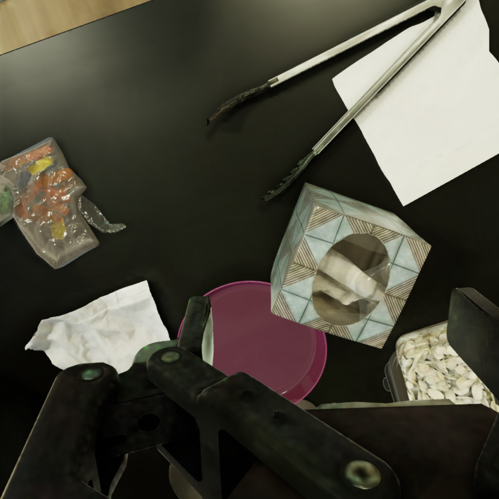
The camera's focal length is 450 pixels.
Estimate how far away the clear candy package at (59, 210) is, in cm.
49.9
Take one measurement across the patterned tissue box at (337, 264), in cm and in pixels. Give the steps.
True size ≈ 13.5 cm
Edges: (280, 244), (410, 291)
Size in pixels = sqrt((410 - 280)^2 + (291 - 244)^2) = 138 px
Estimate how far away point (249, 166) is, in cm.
51.6
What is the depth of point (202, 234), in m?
0.54
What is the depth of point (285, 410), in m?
0.09
